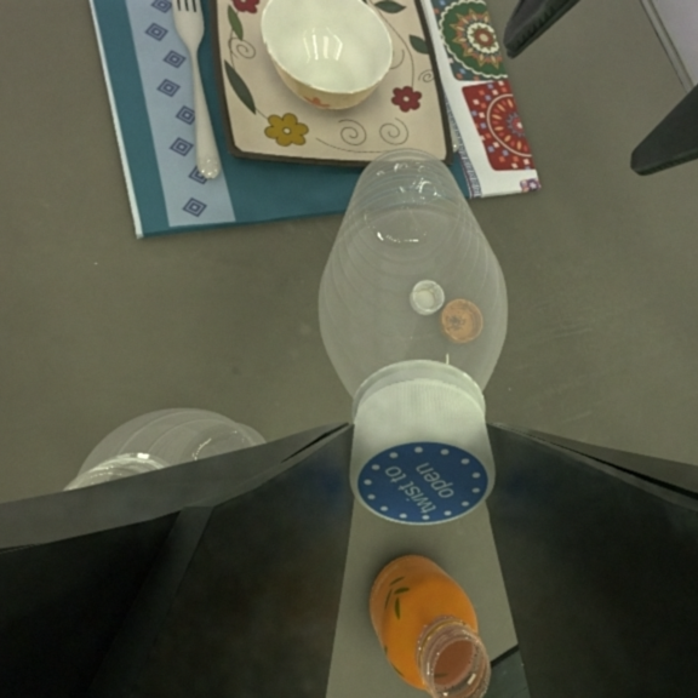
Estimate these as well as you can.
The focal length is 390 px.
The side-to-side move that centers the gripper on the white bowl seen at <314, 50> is 0.085 m to the left.
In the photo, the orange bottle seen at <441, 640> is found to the right of the gripper.
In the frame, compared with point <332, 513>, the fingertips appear higher.
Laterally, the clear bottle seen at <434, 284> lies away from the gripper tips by 0.005 m to the right.
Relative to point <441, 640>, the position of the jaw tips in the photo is higher.
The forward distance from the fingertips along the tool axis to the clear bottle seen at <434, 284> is 0.032 m.
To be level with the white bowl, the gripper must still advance 0.410 m.
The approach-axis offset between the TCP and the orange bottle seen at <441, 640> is 0.019 m.
